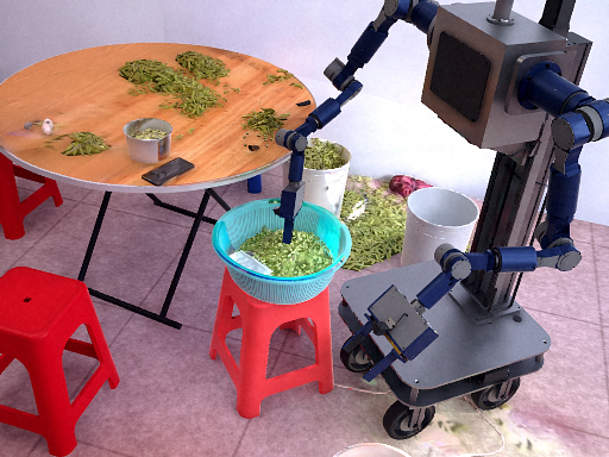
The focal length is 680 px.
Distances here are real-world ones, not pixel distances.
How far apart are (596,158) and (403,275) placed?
1.425 m

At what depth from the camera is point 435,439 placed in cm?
227.0

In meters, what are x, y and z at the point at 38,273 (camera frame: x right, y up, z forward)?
(-0.823, -0.138, 2.119)

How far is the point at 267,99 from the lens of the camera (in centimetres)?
258.5

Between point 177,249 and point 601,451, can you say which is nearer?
point 601,451

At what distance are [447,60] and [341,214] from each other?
64.15 inches

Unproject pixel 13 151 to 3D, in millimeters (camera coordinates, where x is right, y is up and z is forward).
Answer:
(-908, 239, 2137)

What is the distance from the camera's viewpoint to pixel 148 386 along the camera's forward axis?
2363 millimetres

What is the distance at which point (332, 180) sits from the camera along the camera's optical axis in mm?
2972

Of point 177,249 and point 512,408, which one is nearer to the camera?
point 512,408

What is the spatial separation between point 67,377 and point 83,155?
788 mm

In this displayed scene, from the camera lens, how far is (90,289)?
2705 millimetres

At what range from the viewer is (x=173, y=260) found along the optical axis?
293.5cm

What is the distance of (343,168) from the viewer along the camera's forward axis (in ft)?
9.758

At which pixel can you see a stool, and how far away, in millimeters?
(246, 380), 2211 millimeters

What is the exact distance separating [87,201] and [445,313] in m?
1.838

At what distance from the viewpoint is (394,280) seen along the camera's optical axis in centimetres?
237.1
